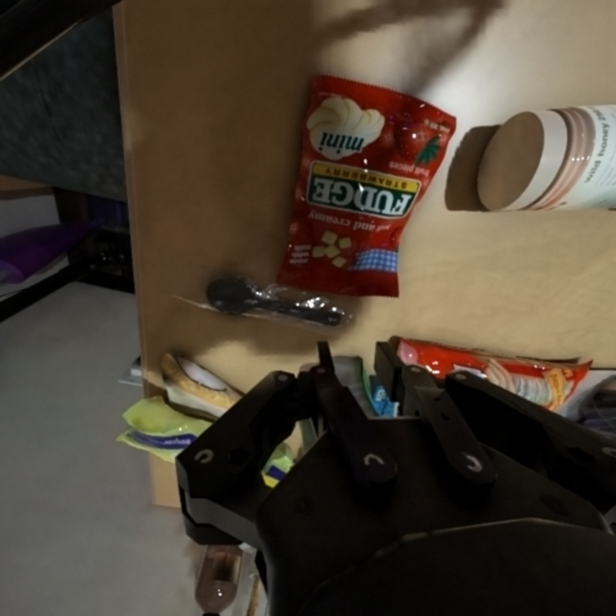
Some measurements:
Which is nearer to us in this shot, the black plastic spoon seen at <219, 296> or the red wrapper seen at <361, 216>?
red wrapper

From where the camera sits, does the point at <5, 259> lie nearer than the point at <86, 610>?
No.

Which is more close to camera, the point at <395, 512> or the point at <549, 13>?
point at <395, 512>

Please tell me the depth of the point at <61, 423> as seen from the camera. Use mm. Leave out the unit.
543

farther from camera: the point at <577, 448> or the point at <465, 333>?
point at <465, 333>

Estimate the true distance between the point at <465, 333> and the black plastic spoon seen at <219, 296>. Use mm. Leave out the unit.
253

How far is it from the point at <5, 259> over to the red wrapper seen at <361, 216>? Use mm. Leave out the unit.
909

